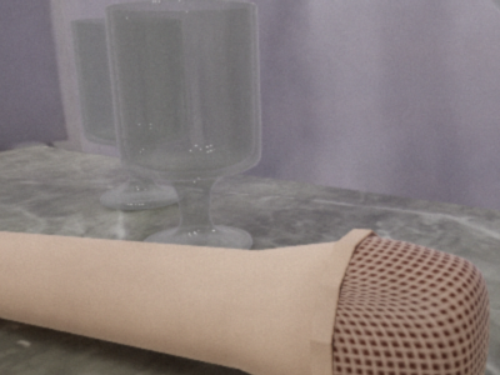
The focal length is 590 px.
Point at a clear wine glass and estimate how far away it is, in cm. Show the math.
Position in the image: (188, 116)
Endpoints: (115, 127), (261, 123)
Apparent size = sqrt((261 - 115)^2 + (127 - 123)^2) = 146 px
Real size ≈ 6.5 cm
Distance = focal length * real size / apparent size = 590 * 6.5 / 146 = 26.3 cm
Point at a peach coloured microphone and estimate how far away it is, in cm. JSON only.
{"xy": [205, 288], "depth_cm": 15.9}
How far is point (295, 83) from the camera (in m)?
0.508
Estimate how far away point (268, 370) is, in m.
0.151
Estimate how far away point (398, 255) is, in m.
0.140
